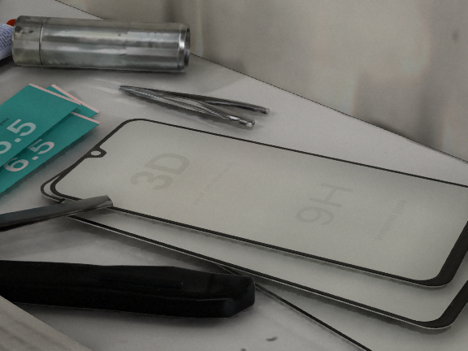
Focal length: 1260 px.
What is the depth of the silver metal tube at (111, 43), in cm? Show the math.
Real size: about 8.3 cm
Opposite edges: (12, 40), (189, 47)
Size in the image = sqrt((189 - 12)^2 + (47 - 40)^2) = 177 px
Depth = focal length * real size / size in the image = 1260 * 8.3 / 177 = 59.1 cm
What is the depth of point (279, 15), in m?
0.558
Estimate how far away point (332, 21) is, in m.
0.542
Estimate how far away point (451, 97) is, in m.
0.510
